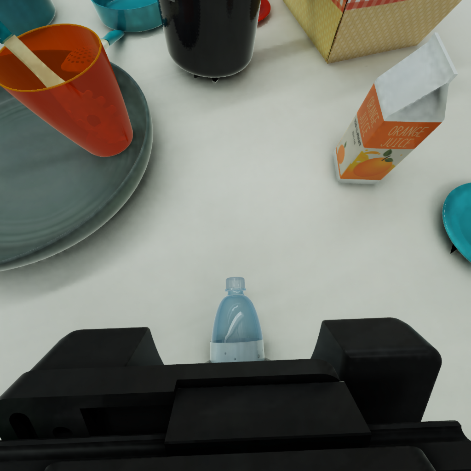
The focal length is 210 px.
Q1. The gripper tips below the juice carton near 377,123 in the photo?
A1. yes

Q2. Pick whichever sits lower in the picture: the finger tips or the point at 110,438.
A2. the point at 110,438

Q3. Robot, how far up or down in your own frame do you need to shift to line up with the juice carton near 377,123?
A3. 15.8cm up

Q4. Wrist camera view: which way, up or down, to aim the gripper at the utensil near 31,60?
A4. up

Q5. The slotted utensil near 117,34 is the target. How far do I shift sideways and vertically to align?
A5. 15.6cm to the left and 29.8cm up

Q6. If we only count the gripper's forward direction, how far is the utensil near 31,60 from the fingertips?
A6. 9.8cm

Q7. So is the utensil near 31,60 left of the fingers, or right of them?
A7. left

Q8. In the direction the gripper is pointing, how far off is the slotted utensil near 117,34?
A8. 25.3cm

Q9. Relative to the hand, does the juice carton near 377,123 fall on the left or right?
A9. right

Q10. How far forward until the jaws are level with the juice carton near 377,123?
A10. 6.1cm

